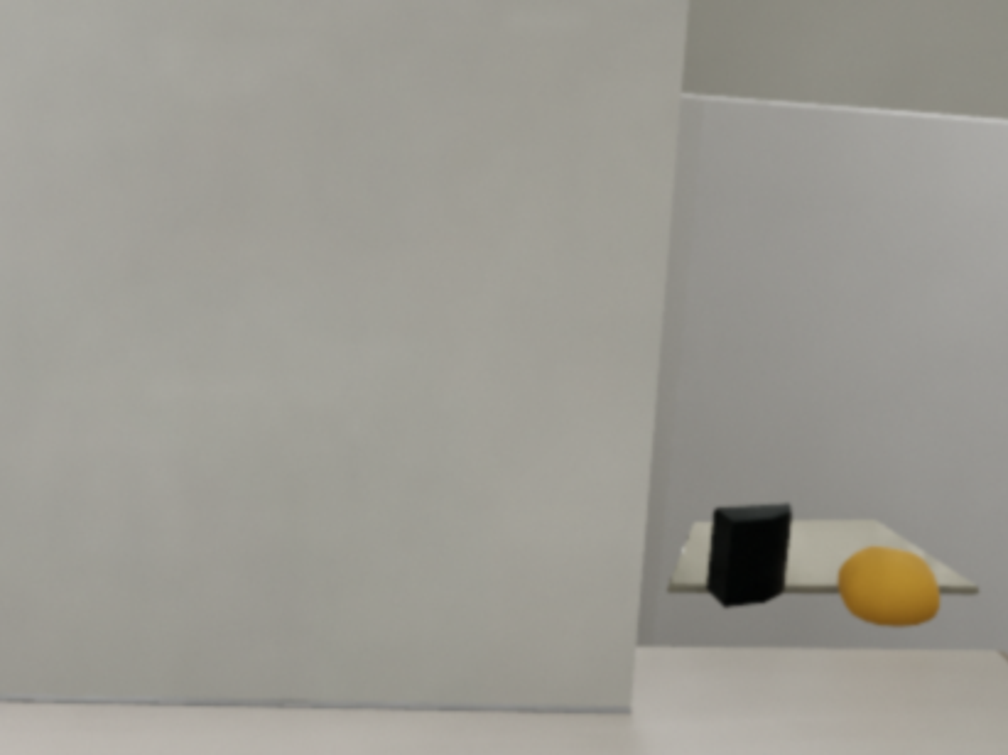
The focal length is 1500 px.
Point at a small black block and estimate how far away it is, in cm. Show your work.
Pixel: (763, 535)
Opposite edges: (744, 605), (753, 505)
Apparent size = sqrt((753 - 744)^2 + (605 - 505)^2) = 100 px
True size: about 2.9 cm
Distance = focal length * true size / apparent size = 1500 * 2.9 / 100 = 43.5 cm
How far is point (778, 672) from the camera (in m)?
0.385
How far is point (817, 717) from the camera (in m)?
0.360
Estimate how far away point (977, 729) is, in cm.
36.0
